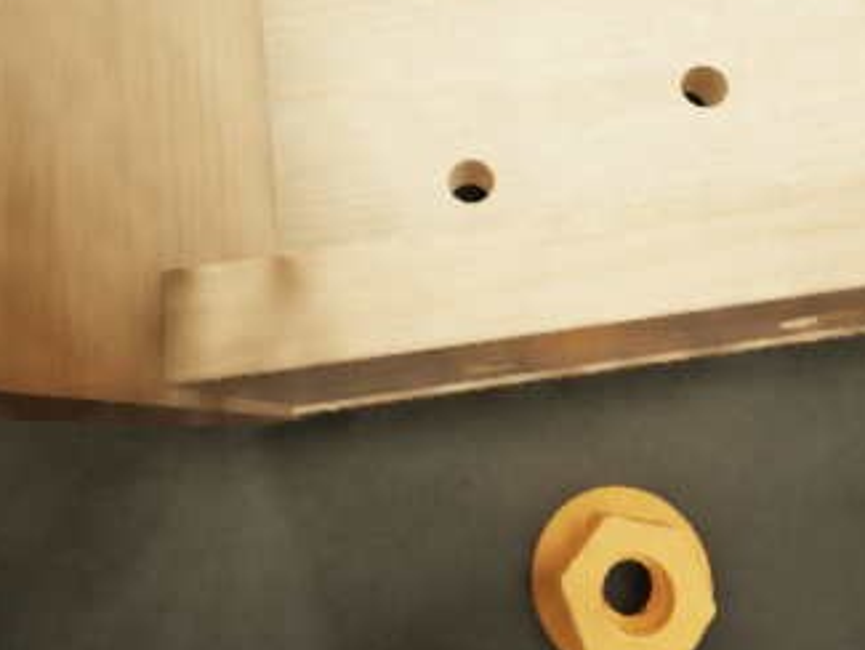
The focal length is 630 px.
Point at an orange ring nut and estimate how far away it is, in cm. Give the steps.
Pixel: (650, 635)
Edge pixels: (532, 584), (709, 584)
Apparent size = 709 - 532 = 177 px
Physical size ≈ 3.2 cm
Distance = focal length · physical size / apparent size = 630 · 3.2 / 177 = 11.4 cm
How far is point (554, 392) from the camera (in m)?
0.131
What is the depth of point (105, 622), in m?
0.120
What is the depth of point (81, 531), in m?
0.124
